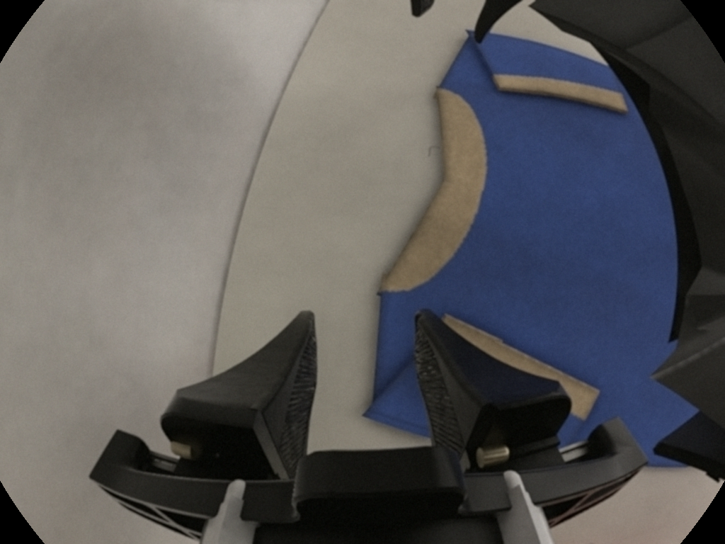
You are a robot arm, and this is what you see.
### Could you check which is nearer to the camera, pixel <384, 121> or pixel <578, 435>?
pixel <578, 435>

### Less than 9cm between the lens and pixel <362, 118>? Reply YES or NO.
NO

### I wonder if pixel <485, 353> is further away from the camera than pixel <360, 508>. Reply YES or NO.
YES

### Estimate depth: pixel <389, 152>. A rough figure will do.
18cm

### Estimate the real-world distance between pixel <362, 118> and pixel <578, 435>. A rough figure will do.
26cm

### I want to know how far pixel <631, 95> is from pixel <360, 508>. A rough figure will do.
4cm

### Tell me the distance between pixel <389, 152> and pixel <485, 353>. A rough figure will do.
15cm

